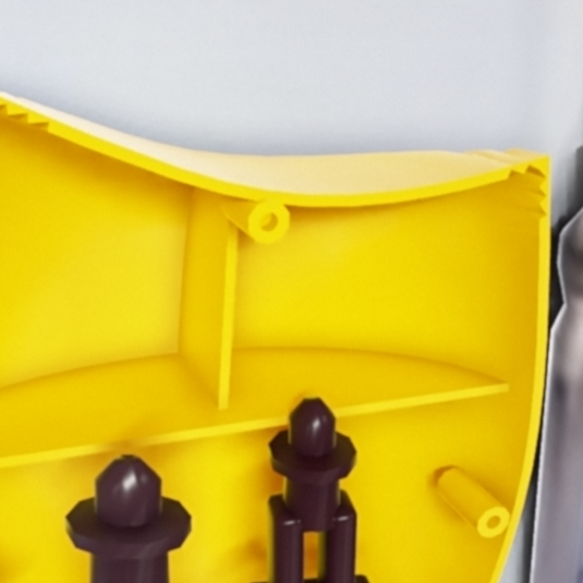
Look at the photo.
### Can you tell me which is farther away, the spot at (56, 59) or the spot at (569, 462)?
spot at (569, 462)

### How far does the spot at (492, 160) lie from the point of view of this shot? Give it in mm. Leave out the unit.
113

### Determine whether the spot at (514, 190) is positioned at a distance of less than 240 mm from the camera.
Yes

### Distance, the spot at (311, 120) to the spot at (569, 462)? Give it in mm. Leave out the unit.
64

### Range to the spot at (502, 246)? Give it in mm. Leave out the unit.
119

